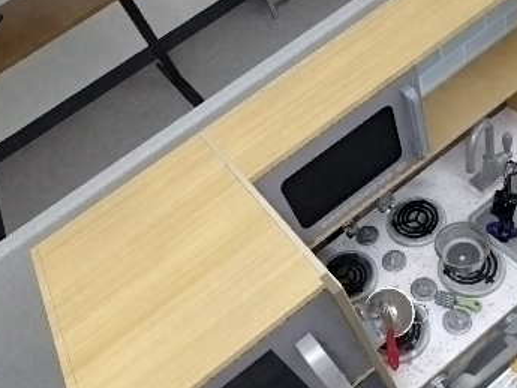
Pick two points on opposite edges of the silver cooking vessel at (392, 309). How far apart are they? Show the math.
Actual size: about 9.6 cm
Edge pixels: (374, 291), (410, 327)
Apparent size = sqrt((410 - 374)^2 + (327 - 291)^2) = 51 px
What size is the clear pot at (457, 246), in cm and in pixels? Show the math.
Actual size: about 11.1 cm
Edge pixels: (443, 226), (482, 265)
Apparent size = sqrt((482 - 443)^2 + (265 - 226)^2) = 55 px
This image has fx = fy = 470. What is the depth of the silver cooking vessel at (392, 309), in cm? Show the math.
Depth = focal length * actual size / apparent size = 470 * 9.6 / 51 = 88.5 cm
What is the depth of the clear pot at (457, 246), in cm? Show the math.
Depth = focal length * actual size / apparent size = 470 * 11.1 / 55 = 94.9 cm
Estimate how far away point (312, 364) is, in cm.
55.5
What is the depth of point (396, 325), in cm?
92.9
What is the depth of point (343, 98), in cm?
70.4
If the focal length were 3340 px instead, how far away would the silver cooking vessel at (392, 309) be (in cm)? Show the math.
Depth = focal length * actual size / apparent size = 3340 * 9.6 / 51 = 628.7 cm
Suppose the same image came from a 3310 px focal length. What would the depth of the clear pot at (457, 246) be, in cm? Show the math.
Depth = focal length * actual size / apparent size = 3310 * 11.1 / 55 = 668.0 cm
